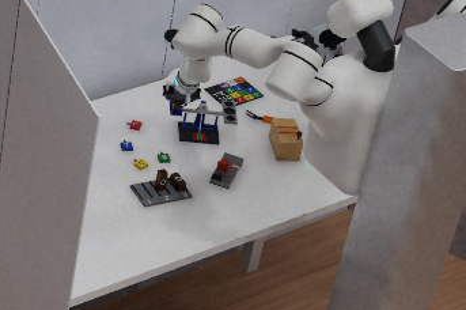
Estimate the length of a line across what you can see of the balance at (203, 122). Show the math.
Physical size ≈ 10.2 cm
Opposite edges: (203, 100), (203, 143)
Apparent size = 143 − 100 = 43 px
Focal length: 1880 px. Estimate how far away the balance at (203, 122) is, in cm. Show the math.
Distance from the camera = focal length × physical size ÷ apparent size = 1880 × 10.2 ÷ 43 = 446.0 cm
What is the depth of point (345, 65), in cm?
388.6
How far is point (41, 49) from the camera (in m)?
3.505
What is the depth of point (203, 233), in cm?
421.2
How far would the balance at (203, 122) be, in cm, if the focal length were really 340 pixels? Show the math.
Distance from the camera = focal length × physical size ÷ apparent size = 340 × 10.2 ÷ 43 = 80.7 cm
